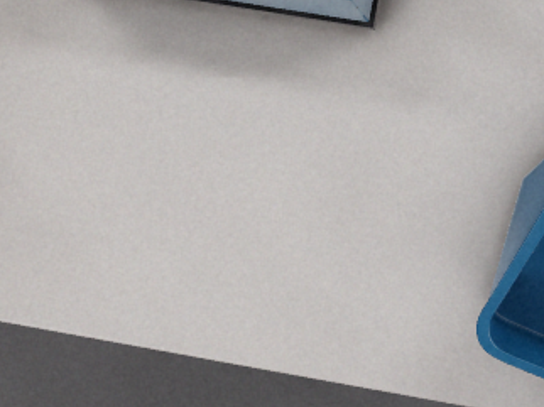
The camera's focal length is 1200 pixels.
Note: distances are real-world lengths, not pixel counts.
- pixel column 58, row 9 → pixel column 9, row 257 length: 8.2 inches
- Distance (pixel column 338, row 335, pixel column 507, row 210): 6.4 inches
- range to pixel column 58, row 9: 39.2 inches
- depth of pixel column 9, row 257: 39.3 inches
